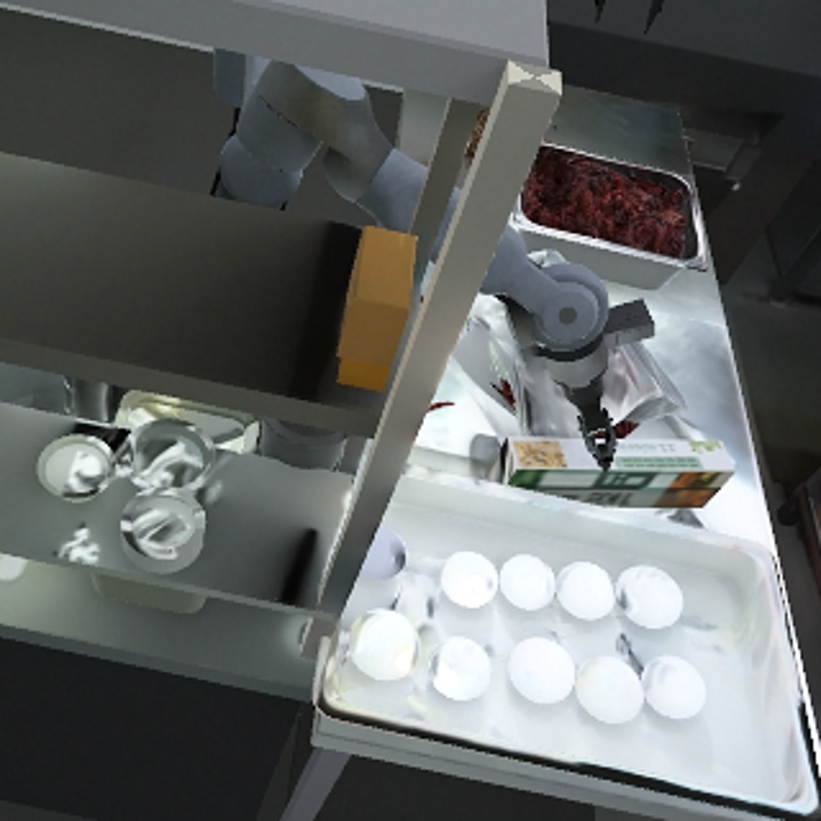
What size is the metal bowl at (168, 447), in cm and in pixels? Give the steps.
Real span ~ 10.7 cm
Edge pixels: (120, 451), (215, 457)
Apparent span = sqrt((215 - 120)**2 + (457 - 451)**2) = 95 px
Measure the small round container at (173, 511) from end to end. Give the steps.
Real span ~ 9.4 cm
Edge pixels: (162, 487), (162, 574)
Apparent span = 574 - 487 = 87 px
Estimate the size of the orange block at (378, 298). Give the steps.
Real span ~ 10.6 cm
Edge pixels: (366, 361), (392, 231)
Apparent span = sqrt((392 - 366)**2 + (361 - 231)**2) = 133 px
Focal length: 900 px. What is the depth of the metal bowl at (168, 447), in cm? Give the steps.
Distance = focal length * real span / apparent span = 900 * 10.7 / 95 = 101.4 cm
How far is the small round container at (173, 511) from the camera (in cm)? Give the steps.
Distance = focal length * real span / apparent span = 900 * 9.4 / 87 = 97.2 cm
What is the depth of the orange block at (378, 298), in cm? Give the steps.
Distance = focal length * real span / apparent span = 900 * 10.6 / 133 = 71.7 cm
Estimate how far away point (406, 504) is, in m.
1.22
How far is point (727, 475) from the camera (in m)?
1.23
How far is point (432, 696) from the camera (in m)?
1.06
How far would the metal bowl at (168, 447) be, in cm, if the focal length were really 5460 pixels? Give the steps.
Distance = focal length * real span / apparent span = 5460 * 10.7 / 95 = 615.0 cm
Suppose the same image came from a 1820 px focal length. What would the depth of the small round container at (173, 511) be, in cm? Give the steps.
Distance = focal length * real span / apparent span = 1820 * 9.4 / 87 = 196.6 cm
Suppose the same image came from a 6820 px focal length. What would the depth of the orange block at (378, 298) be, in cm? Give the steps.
Distance = focal length * real span / apparent span = 6820 * 10.6 / 133 = 543.5 cm
